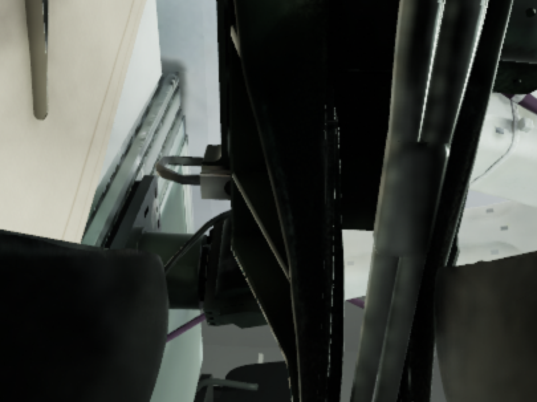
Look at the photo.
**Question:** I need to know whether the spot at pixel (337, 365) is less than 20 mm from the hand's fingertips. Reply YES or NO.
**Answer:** NO.

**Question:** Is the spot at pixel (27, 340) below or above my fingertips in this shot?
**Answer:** Below.

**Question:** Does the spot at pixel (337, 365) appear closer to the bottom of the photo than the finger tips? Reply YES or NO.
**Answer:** YES.

